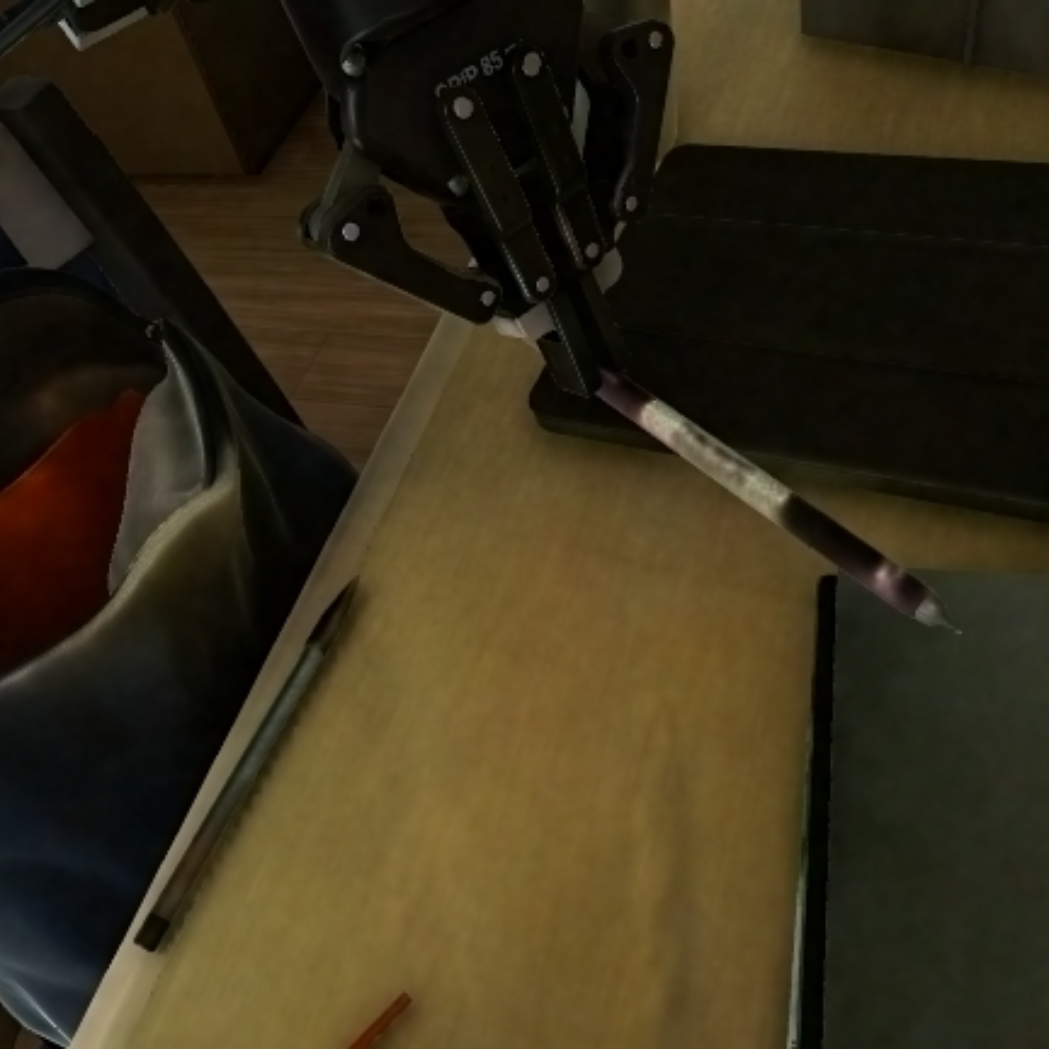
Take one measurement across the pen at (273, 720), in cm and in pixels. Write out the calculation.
Physical size: about 14.7 cm
Endpoints: (141, 949), (358, 575)
Apparent size = sqrt((358 - 141)^2 + (949 - 575)^2) = 432 px
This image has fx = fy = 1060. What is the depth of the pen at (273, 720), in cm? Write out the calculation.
Distance from the camera = focal length * physical size / apparent size = 1060 * 14.7 / 432 = 36.1 cm
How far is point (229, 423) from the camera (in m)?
0.405
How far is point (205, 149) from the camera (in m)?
2.034
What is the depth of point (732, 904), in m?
0.310
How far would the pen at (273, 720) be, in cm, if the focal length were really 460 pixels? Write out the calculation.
Distance from the camera = focal length * physical size / apparent size = 460 * 14.7 / 432 = 15.7 cm
